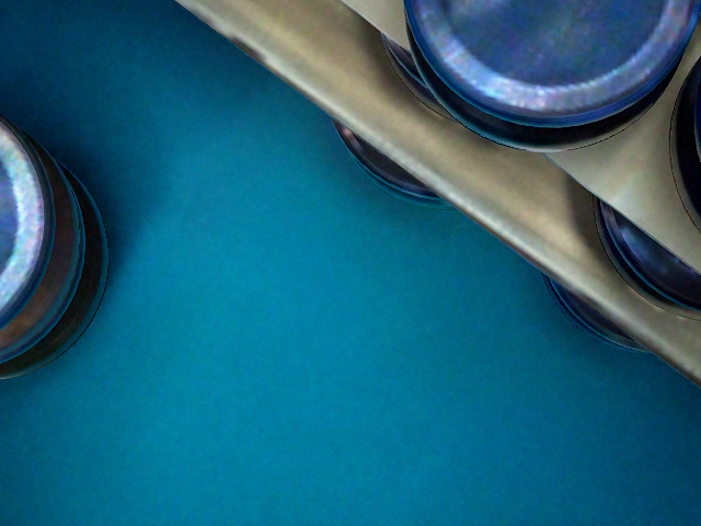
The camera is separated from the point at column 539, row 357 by 591 mm.
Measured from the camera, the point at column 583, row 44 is 461 mm away.
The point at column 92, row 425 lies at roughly 592 mm from the camera.
